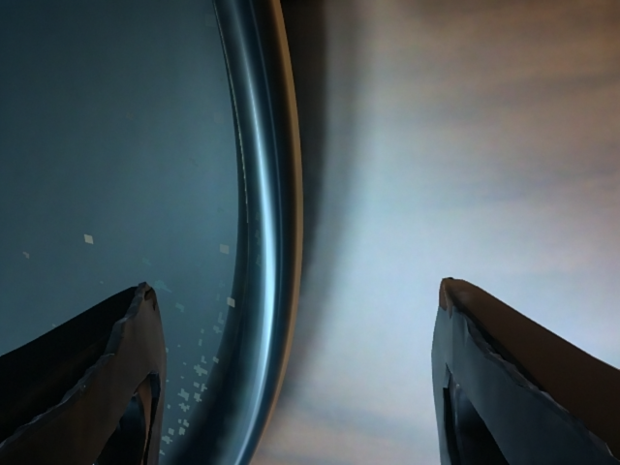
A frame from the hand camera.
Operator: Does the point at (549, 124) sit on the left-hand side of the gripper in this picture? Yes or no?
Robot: no
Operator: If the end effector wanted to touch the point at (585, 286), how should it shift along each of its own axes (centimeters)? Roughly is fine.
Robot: It's 5 cm right, 2 cm down and 4 cm forward in the gripper's frame.
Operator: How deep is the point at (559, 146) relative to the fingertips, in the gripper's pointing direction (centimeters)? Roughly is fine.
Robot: Approx. 4 cm.
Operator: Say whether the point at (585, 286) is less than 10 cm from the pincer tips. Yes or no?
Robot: yes
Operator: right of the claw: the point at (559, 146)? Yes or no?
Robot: yes
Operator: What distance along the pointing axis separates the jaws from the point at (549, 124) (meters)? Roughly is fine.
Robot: 0.04 m or so.
